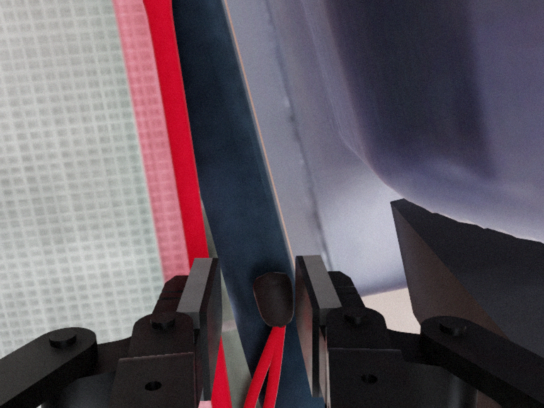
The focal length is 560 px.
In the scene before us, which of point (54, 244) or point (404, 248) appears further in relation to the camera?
point (404, 248)

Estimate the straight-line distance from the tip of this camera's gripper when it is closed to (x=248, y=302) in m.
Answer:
0.019

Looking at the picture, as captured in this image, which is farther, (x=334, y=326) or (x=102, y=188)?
(x=102, y=188)

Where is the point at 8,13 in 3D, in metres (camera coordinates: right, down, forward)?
(-0.068, -0.049, 0.144)

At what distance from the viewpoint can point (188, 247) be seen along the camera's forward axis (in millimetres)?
162

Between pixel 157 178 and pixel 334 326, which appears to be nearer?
pixel 334 326

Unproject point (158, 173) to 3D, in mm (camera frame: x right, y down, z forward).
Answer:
(-32, -9, 158)

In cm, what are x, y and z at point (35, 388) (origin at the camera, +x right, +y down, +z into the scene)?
(-4.0, 3.1, 9.4)

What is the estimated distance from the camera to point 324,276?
0.139 metres

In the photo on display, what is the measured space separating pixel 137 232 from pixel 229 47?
0.059 meters

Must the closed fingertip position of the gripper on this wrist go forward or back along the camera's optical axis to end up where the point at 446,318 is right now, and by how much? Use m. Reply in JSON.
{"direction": "back", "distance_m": 0.042}

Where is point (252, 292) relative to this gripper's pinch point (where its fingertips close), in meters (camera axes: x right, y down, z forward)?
(-0.002, 0.001, 0.018)

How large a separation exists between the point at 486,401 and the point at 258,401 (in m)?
0.295

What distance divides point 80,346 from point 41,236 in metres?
0.067

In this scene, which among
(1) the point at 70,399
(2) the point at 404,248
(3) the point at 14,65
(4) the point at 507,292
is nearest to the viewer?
(1) the point at 70,399

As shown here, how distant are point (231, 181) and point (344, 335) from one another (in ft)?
0.222

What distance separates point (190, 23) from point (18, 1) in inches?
1.72

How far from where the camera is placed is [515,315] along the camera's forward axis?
343 mm

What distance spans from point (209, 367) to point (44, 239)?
2.73 inches

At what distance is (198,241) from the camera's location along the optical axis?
0.530 feet

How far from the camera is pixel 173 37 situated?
146 millimetres

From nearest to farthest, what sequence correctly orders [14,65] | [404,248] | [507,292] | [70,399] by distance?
[70,399], [14,65], [507,292], [404,248]

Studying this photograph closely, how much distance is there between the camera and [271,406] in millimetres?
174

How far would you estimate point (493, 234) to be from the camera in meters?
0.466

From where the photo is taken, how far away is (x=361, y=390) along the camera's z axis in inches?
3.21

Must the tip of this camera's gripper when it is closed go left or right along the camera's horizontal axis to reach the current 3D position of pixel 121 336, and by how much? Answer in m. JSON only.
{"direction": "left", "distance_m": 0.042}

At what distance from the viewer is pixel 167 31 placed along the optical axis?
14.5cm
